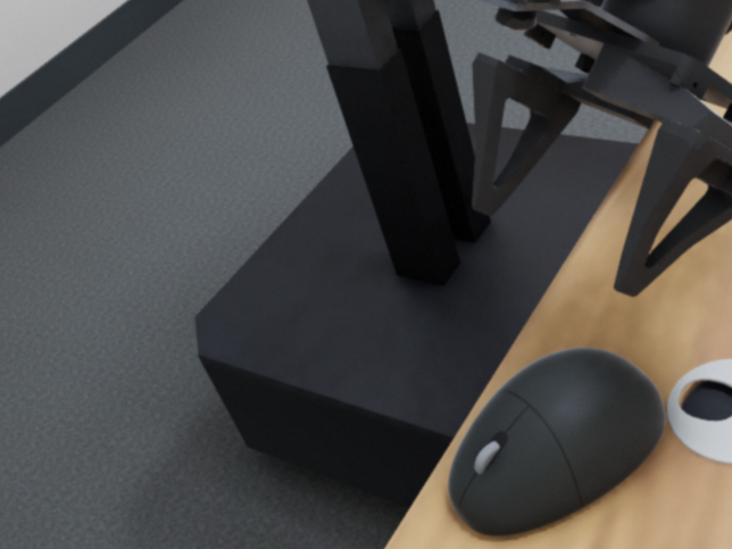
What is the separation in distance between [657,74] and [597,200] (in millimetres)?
1045

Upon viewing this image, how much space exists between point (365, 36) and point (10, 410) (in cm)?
109.0

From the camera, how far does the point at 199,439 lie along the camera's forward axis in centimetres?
166.0

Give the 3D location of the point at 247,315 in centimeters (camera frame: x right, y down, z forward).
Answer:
(-17.3, 6.0, 145.8)

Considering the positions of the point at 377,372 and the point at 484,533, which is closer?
the point at 484,533

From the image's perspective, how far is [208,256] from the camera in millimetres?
2044

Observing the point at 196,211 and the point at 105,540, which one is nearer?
the point at 105,540

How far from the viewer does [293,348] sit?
1.377 meters

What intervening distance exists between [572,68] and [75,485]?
1.357 m

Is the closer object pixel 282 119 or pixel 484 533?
pixel 484 533

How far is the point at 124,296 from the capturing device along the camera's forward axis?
201.9 centimetres

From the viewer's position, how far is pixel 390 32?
117.7cm

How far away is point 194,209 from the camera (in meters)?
2.189

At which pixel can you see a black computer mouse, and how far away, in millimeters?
[542, 439], 472 millimeters

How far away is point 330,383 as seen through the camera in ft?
4.286

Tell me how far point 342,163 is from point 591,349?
1215mm

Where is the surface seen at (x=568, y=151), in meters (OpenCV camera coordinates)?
(0.318, -0.192, 1.544)

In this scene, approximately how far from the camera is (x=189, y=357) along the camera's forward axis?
182.3 centimetres
